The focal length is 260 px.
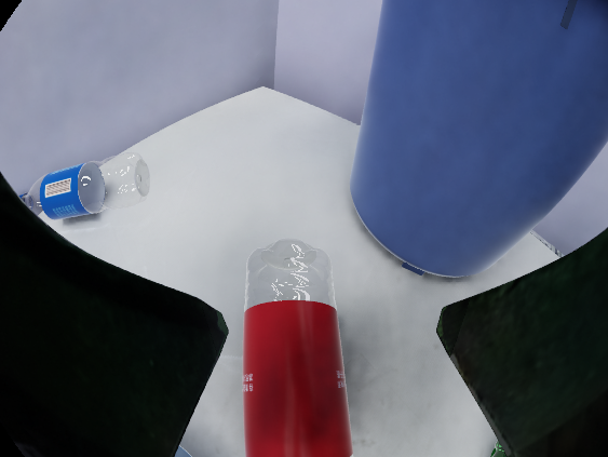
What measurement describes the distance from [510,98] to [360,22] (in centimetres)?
37.6

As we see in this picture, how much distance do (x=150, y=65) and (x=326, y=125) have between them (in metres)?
0.308

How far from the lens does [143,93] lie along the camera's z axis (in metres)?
0.315

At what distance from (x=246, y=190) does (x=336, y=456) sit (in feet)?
0.867

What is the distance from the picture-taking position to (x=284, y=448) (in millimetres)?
93

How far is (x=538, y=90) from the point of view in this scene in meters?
0.075

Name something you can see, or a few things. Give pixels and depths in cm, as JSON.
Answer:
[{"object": "blue bin", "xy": [491, 132], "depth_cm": 10.7}, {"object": "clear plastic bottle", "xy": [314, 422], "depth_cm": 10.3}]

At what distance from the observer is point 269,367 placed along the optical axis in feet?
0.400

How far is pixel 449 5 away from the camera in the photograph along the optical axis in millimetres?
80

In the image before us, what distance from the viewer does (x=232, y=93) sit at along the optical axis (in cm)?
46.7

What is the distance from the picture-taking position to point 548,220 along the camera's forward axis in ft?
1.008

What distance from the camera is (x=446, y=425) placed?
0.143m

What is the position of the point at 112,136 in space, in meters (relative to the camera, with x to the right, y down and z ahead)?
(-0.307, -0.144, 0.313)

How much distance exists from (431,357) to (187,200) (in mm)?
296

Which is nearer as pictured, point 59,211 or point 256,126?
point 59,211

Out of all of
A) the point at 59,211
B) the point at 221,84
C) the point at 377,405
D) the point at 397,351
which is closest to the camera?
the point at 377,405

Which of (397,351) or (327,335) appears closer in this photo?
(327,335)

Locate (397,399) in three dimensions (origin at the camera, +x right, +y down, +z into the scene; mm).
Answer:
(72, 135, 161)
